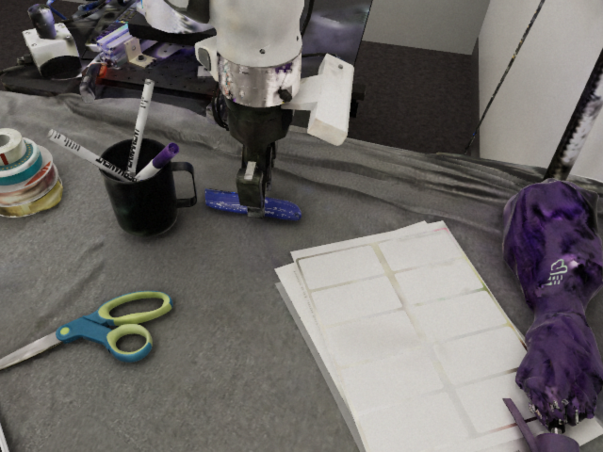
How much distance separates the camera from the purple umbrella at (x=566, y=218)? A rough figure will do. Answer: 61 centimeters
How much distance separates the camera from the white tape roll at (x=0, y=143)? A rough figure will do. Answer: 66 centimeters
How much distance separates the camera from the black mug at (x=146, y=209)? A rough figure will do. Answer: 61 centimeters
